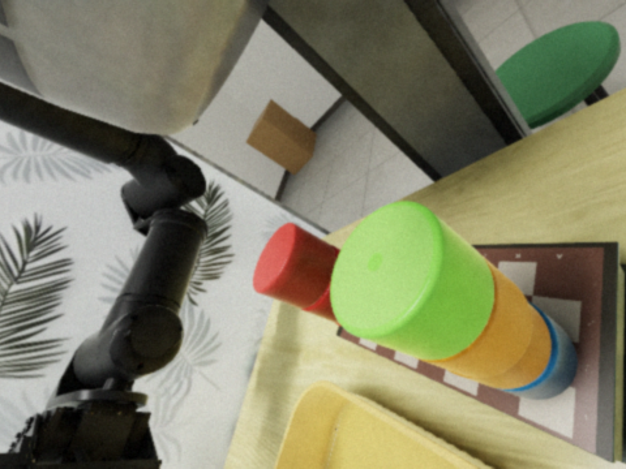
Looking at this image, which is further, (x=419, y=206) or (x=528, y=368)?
(x=528, y=368)

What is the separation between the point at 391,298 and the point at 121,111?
7.54 inches

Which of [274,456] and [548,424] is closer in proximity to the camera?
[548,424]

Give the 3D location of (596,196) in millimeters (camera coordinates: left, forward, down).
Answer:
(-235, 192, -31)

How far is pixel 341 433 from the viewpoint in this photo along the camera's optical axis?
0.29 meters

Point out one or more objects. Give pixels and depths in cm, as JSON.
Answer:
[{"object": "green cylinder", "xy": [425, 266], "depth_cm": 7.7}, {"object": "orange cylinder", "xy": [497, 357], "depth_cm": 9.7}, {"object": "red cylinder", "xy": [296, 259], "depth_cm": 17.1}, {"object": "blue cylinder", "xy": [548, 386], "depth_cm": 12.6}]

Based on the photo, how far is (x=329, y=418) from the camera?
302 millimetres

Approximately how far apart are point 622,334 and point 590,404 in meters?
0.06

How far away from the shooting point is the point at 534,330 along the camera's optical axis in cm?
11.3

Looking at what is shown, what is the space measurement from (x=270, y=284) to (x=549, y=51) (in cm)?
93.5

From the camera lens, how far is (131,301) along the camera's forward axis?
0.35 meters

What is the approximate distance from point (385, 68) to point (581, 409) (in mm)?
362

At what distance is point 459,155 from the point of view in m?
0.40

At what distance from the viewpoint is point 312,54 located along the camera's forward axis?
13.14 inches

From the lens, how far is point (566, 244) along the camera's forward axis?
6.48 inches

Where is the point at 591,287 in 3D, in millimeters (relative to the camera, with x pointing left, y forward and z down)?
(-173, 145, 33)

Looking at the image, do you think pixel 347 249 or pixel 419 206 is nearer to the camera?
pixel 419 206

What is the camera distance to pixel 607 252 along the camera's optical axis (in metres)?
0.14
